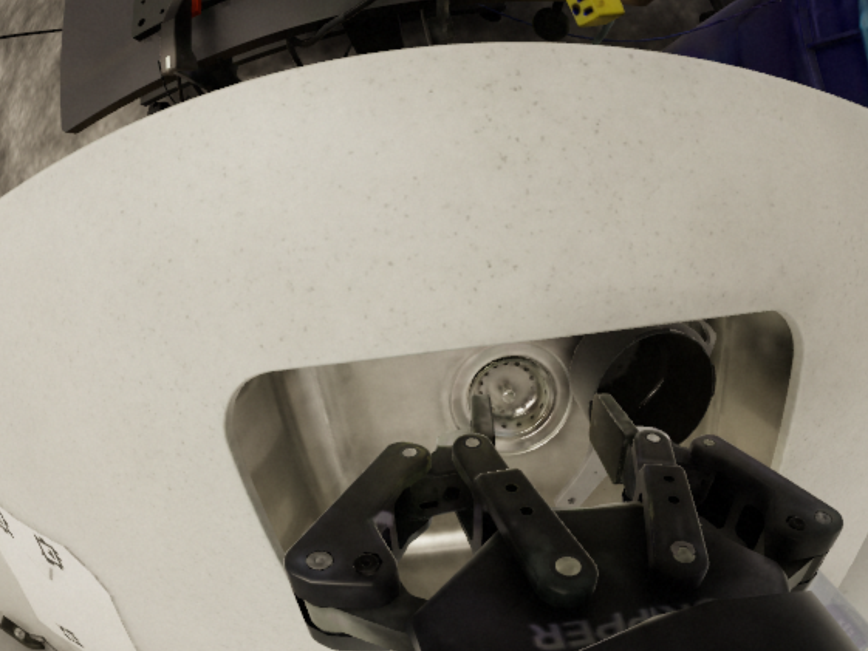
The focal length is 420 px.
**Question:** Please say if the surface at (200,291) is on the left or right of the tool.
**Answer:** Left

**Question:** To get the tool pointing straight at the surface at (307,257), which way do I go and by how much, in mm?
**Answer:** 107 mm to the left, then 62 mm up

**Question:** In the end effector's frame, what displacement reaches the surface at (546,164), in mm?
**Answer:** 8 mm to the right, then 104 mm up, then 45 mm forward

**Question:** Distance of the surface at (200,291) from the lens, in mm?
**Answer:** 181 mm

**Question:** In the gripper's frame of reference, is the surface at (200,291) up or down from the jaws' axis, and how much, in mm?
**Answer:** 50 mm up

